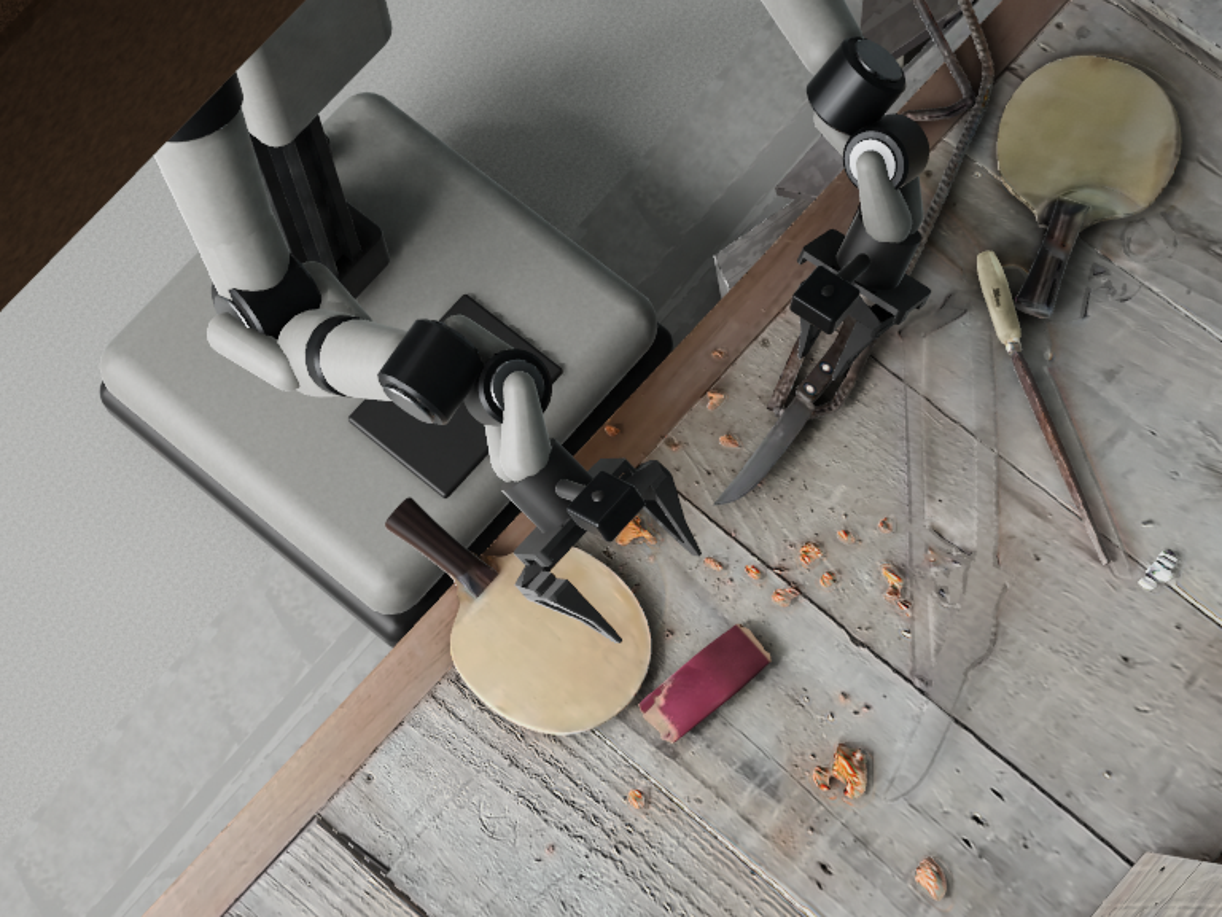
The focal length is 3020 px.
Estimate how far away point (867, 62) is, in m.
2.420
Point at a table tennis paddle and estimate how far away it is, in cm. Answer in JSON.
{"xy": [1055, 150], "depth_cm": 262.9}
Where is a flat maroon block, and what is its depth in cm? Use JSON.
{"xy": [667, 712], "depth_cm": 246.9}
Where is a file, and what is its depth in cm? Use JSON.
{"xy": [993, 274], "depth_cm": 257.8}
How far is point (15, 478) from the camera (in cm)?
359.2
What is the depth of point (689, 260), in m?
3.646
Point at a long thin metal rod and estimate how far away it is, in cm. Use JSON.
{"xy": [969, 134], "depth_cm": 264.0}
